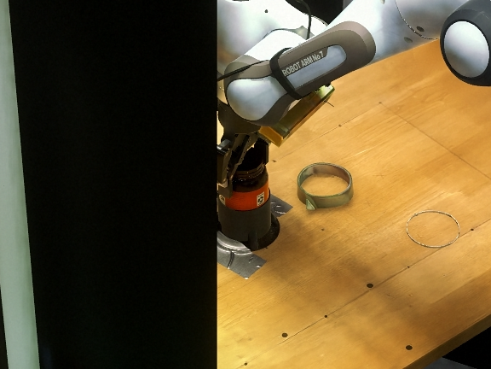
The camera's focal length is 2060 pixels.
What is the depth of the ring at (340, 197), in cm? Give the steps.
Physical size ≈ 8.5 cm
Edge pixels: (296, 188), (352, 181)
Size in the image = √((352 − 296)² + (188 − 181)²) = 56 px
Distance from the camera = focal length × physical size / size in the image = 2060 × 8.5 / 56 = 312.7 cm
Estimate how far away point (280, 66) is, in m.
2.657
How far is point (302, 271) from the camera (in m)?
3.000
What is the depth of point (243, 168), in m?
2.975
